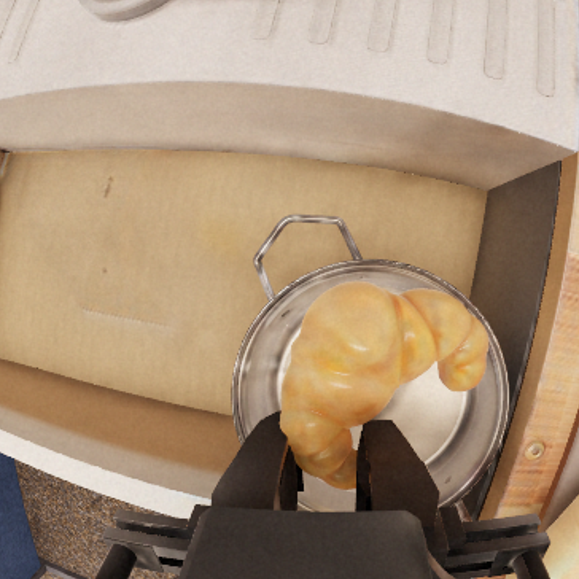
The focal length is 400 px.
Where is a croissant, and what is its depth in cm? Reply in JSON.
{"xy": [339, 361], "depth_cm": 9.1}
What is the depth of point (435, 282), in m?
0.136
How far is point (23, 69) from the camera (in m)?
0.100
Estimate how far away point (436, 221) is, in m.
0.200
